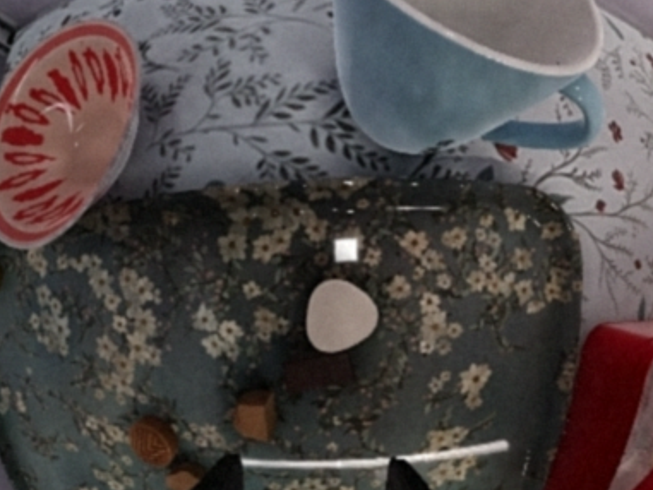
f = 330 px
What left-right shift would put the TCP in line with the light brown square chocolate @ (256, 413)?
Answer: 1.2 inches to the left
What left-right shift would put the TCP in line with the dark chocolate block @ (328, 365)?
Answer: 0.2 inches to the right
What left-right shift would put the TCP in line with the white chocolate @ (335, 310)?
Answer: 0.3 inches to the right
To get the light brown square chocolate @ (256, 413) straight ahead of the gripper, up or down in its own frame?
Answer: down
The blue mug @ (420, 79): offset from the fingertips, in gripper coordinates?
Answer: 1.1 inches to the right / 4.3 inches up / 1.1 inches forward
